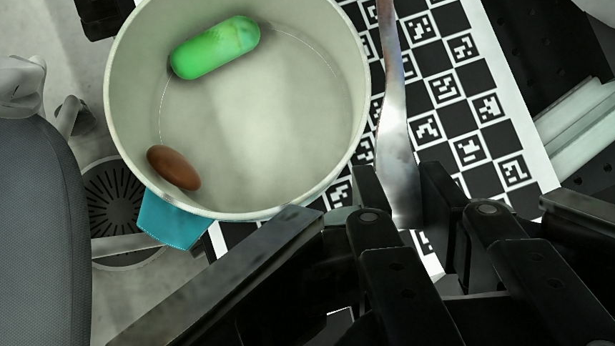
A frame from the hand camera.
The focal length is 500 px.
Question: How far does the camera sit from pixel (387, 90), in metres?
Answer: 0.173m

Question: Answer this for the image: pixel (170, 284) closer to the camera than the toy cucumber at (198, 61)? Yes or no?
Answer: no

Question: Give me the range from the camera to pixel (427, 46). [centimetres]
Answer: 30.4cm

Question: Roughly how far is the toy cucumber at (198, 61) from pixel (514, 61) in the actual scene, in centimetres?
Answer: 22.6cm

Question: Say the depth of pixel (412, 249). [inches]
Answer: 4.1in

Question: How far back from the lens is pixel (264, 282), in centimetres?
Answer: 10.5cm

